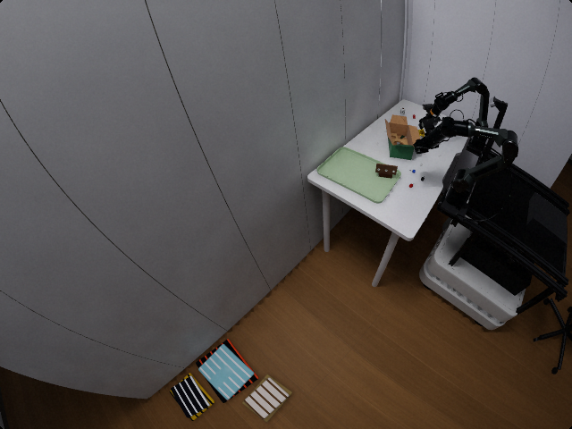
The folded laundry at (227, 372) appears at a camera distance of 127.8cm.
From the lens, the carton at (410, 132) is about 121.7cm away.
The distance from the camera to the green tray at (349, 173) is 119.2cm.
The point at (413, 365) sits 117.2cm from the camera.
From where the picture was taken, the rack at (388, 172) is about 112.2cm away.
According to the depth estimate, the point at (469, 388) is 96.2cm from the camera.
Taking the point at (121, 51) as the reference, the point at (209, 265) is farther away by 63.5cm.
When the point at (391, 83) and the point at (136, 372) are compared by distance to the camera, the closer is the point at (136, 372).
